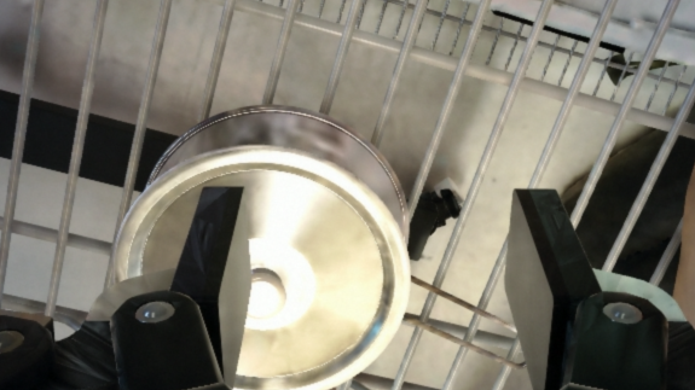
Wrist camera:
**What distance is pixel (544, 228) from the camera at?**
14.2 centimetres

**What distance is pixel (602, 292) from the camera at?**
12.0 centimetres

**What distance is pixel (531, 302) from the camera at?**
14.0 centimetres

